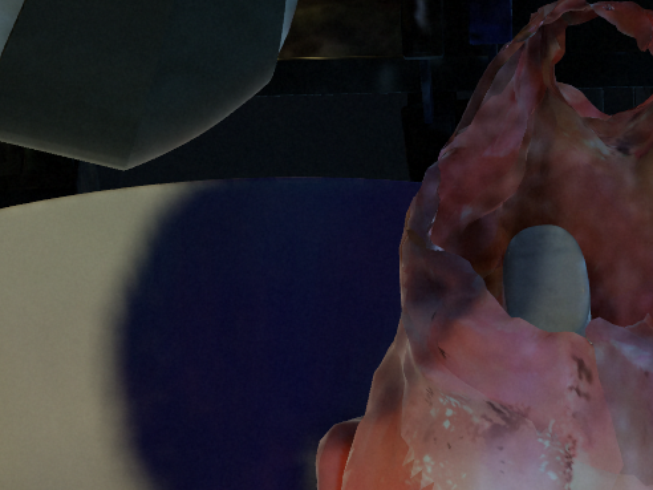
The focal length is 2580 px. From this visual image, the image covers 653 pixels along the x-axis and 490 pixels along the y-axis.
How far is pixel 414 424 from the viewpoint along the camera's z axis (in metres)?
0.82

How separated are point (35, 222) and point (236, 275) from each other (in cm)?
8.8

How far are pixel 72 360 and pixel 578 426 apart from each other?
0.934 ft

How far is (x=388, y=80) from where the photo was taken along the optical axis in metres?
1.19

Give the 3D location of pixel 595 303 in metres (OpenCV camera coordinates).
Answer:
(0.098, 0.021, 0.938)

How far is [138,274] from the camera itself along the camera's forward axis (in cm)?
102.7

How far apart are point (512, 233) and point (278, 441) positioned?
0.414ft

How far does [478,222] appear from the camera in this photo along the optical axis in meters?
0.91

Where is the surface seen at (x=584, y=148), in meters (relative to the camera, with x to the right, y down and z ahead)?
(0.092, -0.034, 0.914)

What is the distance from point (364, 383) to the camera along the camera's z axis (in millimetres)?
987

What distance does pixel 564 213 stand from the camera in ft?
3.02

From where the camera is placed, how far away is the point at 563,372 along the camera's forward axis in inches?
30.61

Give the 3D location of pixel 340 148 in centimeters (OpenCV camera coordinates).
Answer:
(1.2, -8.1, 215.3)

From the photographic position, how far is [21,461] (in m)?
0.98

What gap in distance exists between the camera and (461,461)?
0.81 metres
